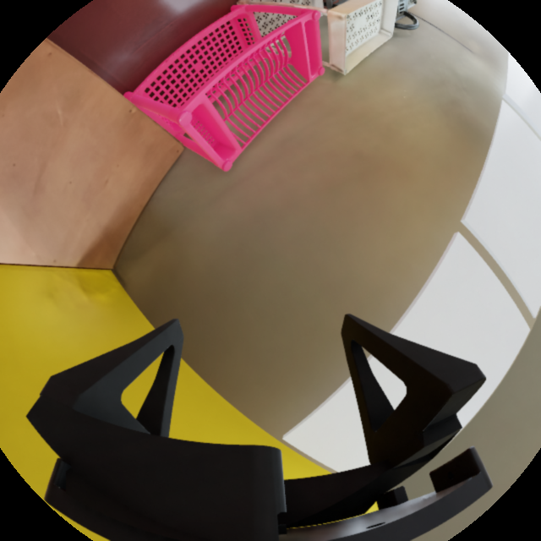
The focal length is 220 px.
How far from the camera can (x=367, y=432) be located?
7.8 centimetres

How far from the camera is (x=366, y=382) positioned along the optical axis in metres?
0.091

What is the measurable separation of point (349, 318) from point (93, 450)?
0.115m

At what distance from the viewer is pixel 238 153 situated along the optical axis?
49.5 cm

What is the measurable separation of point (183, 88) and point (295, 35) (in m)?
0.341

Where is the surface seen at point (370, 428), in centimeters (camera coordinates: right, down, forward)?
(4.5, 7.1, 7.5)

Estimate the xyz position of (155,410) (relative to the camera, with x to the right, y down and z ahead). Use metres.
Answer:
(-0.053, 0.064, 0.079)

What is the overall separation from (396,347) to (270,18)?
3.052ft

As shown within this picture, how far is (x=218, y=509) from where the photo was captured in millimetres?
21

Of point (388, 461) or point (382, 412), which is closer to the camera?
point (388, 461)

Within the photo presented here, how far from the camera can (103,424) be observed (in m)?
0.032

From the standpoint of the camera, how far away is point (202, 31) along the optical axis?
0.302 meters

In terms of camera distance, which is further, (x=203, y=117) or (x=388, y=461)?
(x=203, y=117)

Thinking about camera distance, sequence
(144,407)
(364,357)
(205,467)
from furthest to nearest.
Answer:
1. (364,357)
2. (144,407)
3. (205,467)

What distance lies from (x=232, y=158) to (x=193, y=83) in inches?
12.14

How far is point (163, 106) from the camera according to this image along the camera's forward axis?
0.299 metres

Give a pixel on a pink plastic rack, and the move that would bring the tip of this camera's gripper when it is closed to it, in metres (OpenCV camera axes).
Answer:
(166, 108), offset (-0.181, -0.321, 0.180)

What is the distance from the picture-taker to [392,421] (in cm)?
6.1
